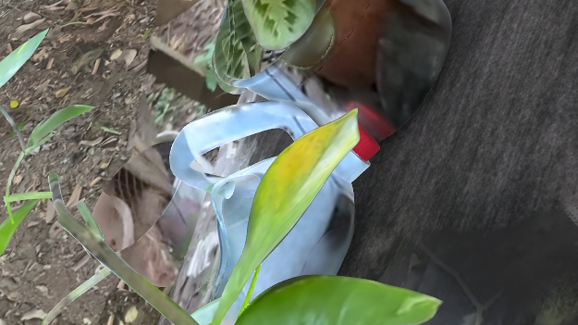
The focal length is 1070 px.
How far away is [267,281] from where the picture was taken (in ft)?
2.018

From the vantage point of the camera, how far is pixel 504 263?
571 mm

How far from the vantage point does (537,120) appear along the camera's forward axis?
24.17 inches

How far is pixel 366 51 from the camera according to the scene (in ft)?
2.194

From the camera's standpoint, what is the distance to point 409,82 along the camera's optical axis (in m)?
0.694

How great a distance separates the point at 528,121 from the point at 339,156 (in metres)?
0.192

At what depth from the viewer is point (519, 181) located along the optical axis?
0.597m

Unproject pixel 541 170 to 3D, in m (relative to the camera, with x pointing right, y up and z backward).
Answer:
(0.139, -0.005, -0.591)

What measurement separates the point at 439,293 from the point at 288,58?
0.168 meters

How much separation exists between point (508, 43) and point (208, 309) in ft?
0.983

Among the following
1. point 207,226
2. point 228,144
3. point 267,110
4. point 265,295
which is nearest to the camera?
point 265,295

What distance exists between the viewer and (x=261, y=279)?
0.612 meters

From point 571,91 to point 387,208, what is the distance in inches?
5.30

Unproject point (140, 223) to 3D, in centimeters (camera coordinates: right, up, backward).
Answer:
(-29.3, -12.0, -210.4)

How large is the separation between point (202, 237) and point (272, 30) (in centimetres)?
24.1

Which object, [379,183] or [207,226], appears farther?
[207,226]

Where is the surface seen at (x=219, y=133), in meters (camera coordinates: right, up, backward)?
(-0.044, 0.018, -0.680)

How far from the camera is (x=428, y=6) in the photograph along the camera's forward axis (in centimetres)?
70.7

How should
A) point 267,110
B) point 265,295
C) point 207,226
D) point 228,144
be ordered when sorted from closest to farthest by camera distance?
1. point 265,295
2. point 267,110
3. point 207,226
4. point 228,144

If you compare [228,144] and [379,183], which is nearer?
[379,183]

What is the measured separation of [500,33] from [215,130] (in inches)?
7.61

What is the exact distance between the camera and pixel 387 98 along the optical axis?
27.18 inches
